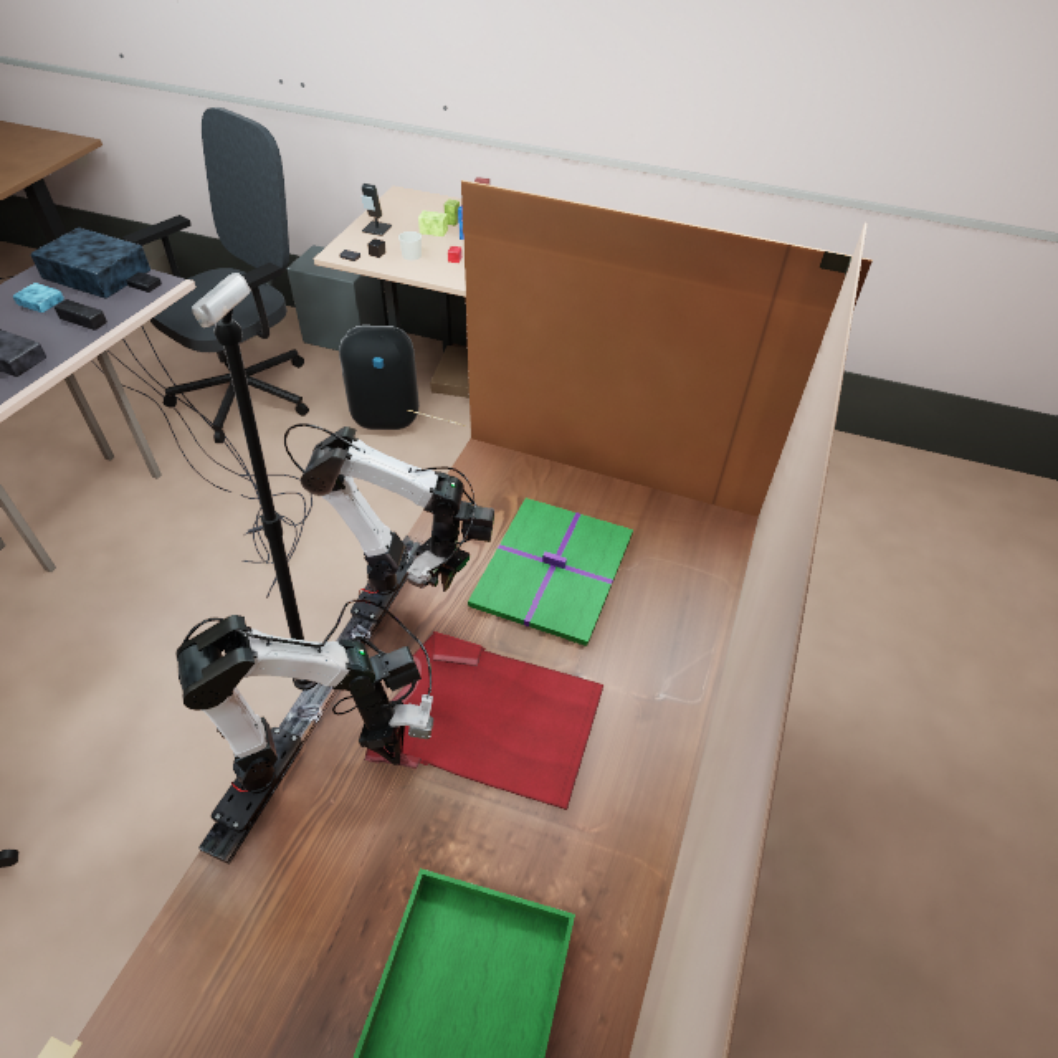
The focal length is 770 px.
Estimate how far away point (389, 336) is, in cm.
301.4
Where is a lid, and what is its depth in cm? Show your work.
Location: (524, 579)
Edge pixels: (496, 549), (610, 588)
Size in the image = sqrt((610 - 496)^2 + (588 - 549)^2) = 120 px
Physical size: about 29.2 cm
Depth = focal length * physical size / size in the image = 770 * 29.2 / 120 = 187.4 cm
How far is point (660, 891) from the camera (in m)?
1.363
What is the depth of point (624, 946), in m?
1.302
